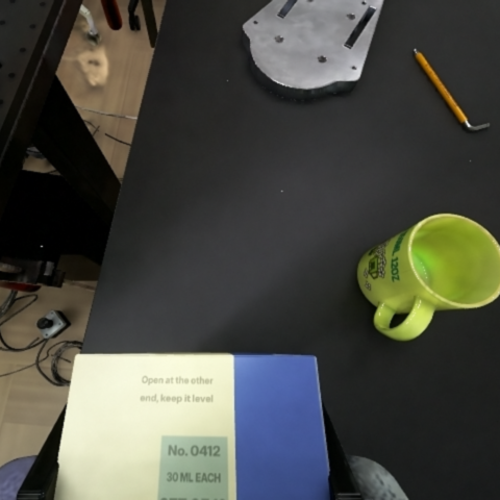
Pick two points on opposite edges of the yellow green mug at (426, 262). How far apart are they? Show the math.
Real span ≈ 7.9 cm
Edge pixels: (410, 227), (448, 310)
Apparent span = √((448 - 410)² + (310 - 227)²) = 91 px
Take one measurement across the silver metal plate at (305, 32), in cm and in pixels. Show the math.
Real span ≈ 17.7 cm
Edge pixels: (247, 50), (368, 50)
Apparent span = 368 - 247 = 121 px
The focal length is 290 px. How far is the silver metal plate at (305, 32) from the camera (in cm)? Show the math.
Distance from the camera = focal length · real span / apparent span = 290 · 17.7 / 121 = 42.4 cm
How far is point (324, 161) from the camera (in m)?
0.387
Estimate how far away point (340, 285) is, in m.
0.340
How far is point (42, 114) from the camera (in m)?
0.377
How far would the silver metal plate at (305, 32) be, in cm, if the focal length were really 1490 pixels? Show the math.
Distance from the camera = focal length · real span / apparent span = 1490 · 17.7 / 121 = 218.0 cm
